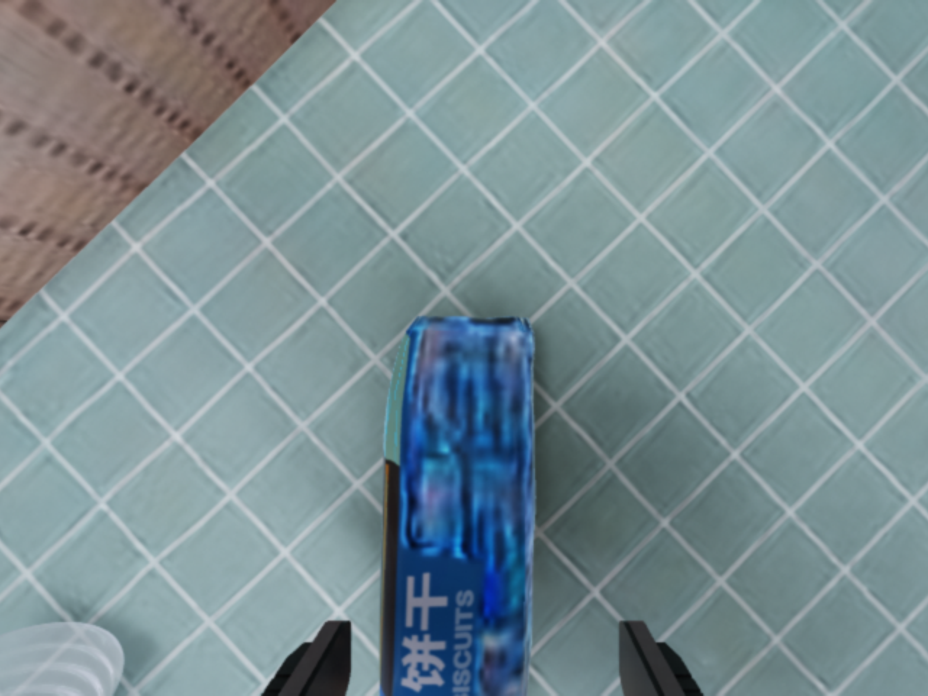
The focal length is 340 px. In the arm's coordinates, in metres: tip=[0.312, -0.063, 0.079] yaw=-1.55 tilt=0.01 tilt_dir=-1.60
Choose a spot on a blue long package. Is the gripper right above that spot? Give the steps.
Blue long package: at (474, 632)
Going straight down, the gripper lands at: (486, 619)
Offset right in the image ≈ -0.004 m
Offset up in the image ≈ -0.005 m
Image right, in the arm's axes = (cos(yaw), sin(yaw)) = (cos(-1.55), sin(-1.55)) = (0.021, -1.000)
Image up, in the arm's axes = (-sin(yaw), cos(yaw)) = (1.000, 0.021)
Move = offset right × image right + offset up × image up = -0.004 × (0.021, -1.000) + (-0.005) × (1.000, 0.021) = (-0.005, 0.004) m
Goal = tip + move = (0.312, -0.063) + (-0.005, 0.004) = (0.307, -0.059) m
Length of the move = √((-0.005)² + 0.004²) = 0.006 m
Lined up (within 0.02 m)? 0.006 < 0.02, so yes
